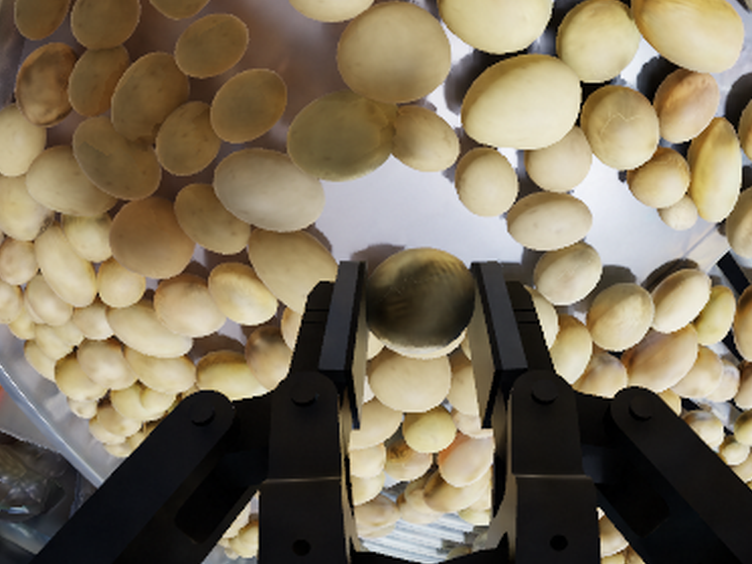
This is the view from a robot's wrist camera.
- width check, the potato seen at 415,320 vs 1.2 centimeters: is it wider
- yes
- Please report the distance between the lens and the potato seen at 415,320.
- 0.103 meters
